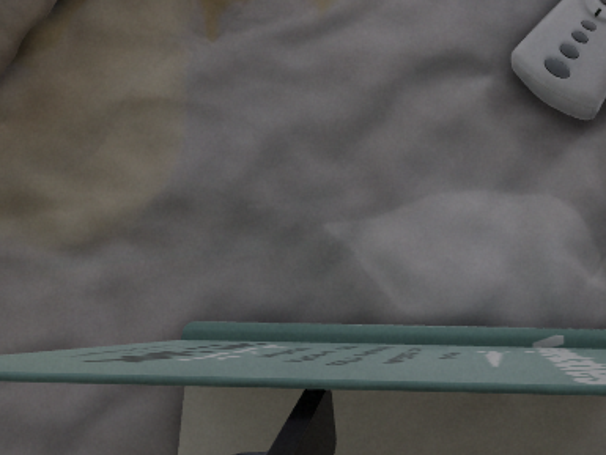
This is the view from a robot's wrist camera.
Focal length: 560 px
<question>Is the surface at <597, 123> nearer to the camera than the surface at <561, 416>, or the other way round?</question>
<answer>surface at <561, 416></answer>
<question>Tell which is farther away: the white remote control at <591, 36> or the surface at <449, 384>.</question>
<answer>white remote control at <591, 36></answer>
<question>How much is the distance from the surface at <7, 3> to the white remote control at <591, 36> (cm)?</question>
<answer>33.1</answer>
